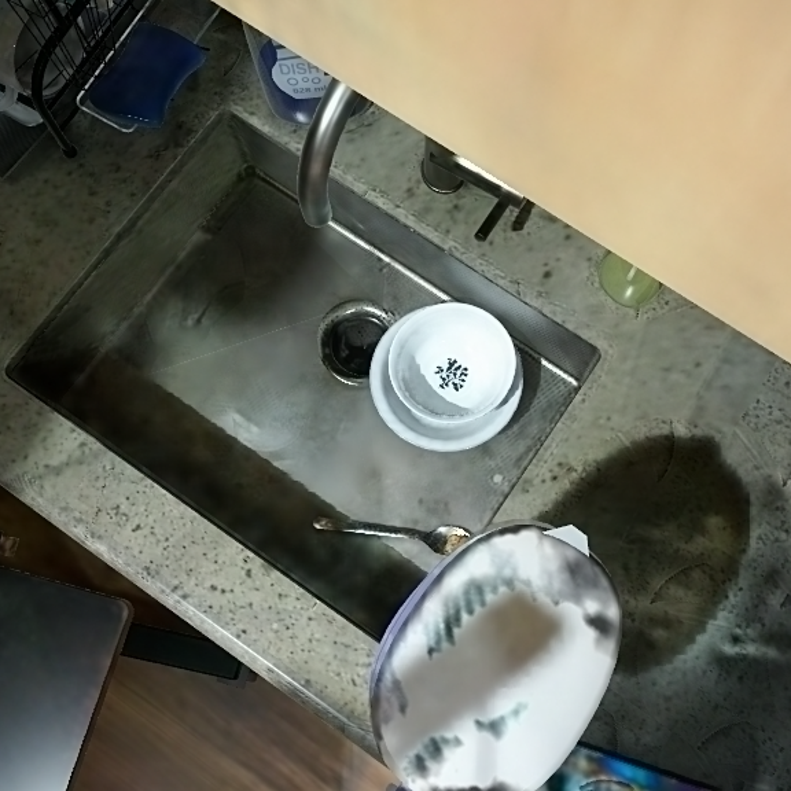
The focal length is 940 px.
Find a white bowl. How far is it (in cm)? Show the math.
Location: (429, 364)
Edge pixels: (408, 407), (496, 318)
Size in pixels = sqrt((496 - 408)**2 + (407 - 318)**2) = 125 px
Actual size ~ 14.9 cm
Depth = focal length * actual size / size in pixels = 940 * 14.9 / 125 = 112.0 cm
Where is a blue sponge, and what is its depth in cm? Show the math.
Location: (150, 46)
Edge pixels: (116, 121), (175, 33)
Size in pixels = sqrt((175 - 116)**2 + (121 - 33)**2) = 106 px
Actual size ~ 11.6 cm
Depth = focal length * actual size / size in pixels = 940 * 11.6 / 106 = 102.9 cm
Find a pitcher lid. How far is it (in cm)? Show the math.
Location: (530, 600)
Edge pixels: (414, 605), (588, 722)
Size in pixels = sqrt((588 - 414)**2 + (722 - 605)**2) = 210 px
Actual size ~ 15.0 cm
Depth = focal length * actual size / size in pixels = 940 * 15.0 / 210 = 67.1 cm
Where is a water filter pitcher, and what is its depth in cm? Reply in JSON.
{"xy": [508, 522], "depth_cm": 72.8}
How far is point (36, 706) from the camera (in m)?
0.927
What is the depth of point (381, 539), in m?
1.112
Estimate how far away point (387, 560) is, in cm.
110.5
